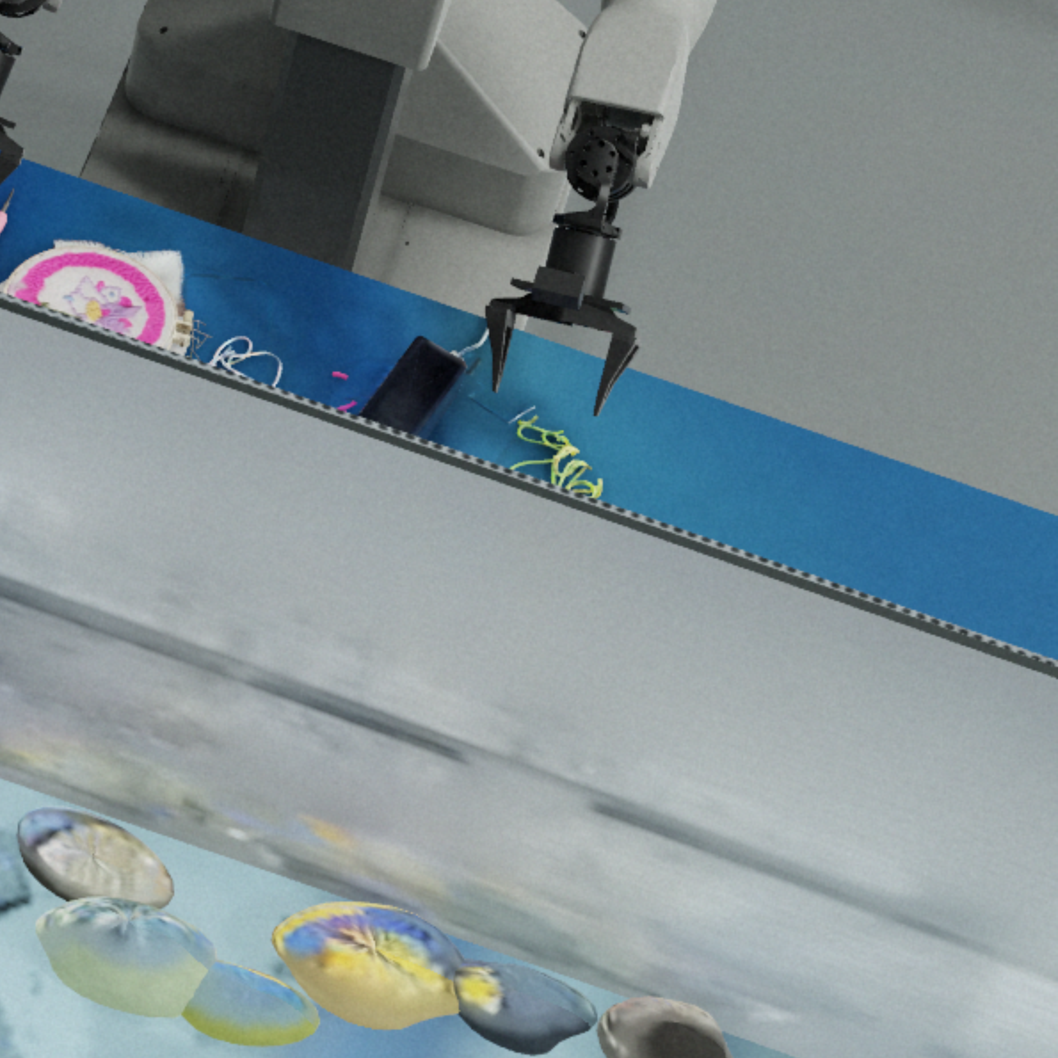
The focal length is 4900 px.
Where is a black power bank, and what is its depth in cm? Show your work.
Position in the image: (432, 368)
Endpoints: (390, 371), (446, 412)
Apparent size = √((446 − 390)² + (412 − 371)²) = 69 px
Real size ≈ 6.7 cm
Depth = focal length × real size / apparent size = 4900 × 6.7 / 69 = 475.8 cm
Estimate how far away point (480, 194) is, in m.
5.240
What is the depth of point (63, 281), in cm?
450.6
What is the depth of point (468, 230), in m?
5.271
